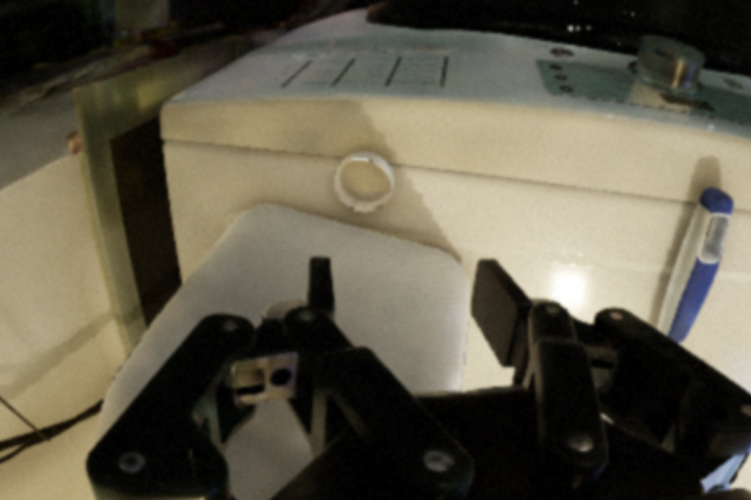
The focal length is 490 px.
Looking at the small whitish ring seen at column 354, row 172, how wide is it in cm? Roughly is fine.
3cm

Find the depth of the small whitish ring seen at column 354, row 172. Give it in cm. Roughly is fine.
28cm

